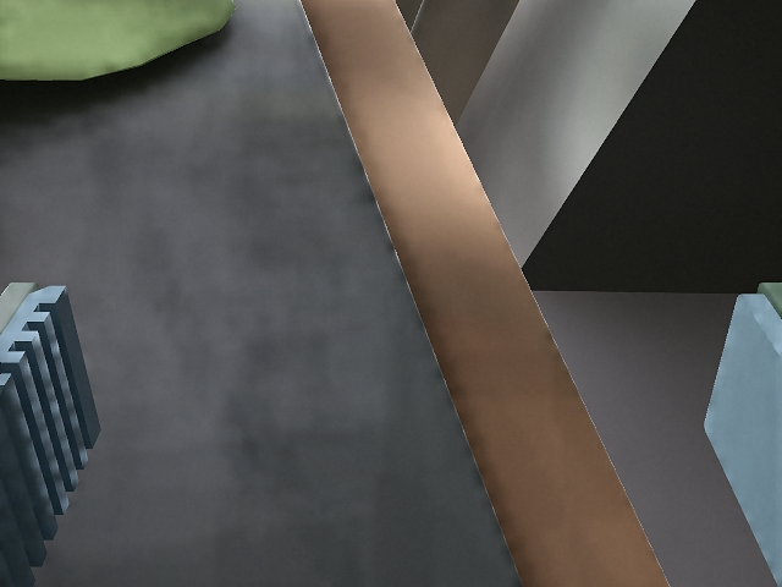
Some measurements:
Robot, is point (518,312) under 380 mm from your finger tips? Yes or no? yes
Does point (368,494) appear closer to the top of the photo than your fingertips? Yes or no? no
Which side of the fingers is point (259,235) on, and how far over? left 54 mm
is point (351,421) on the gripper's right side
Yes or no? no
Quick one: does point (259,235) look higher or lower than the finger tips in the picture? higher
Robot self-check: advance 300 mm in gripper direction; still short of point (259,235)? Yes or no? no
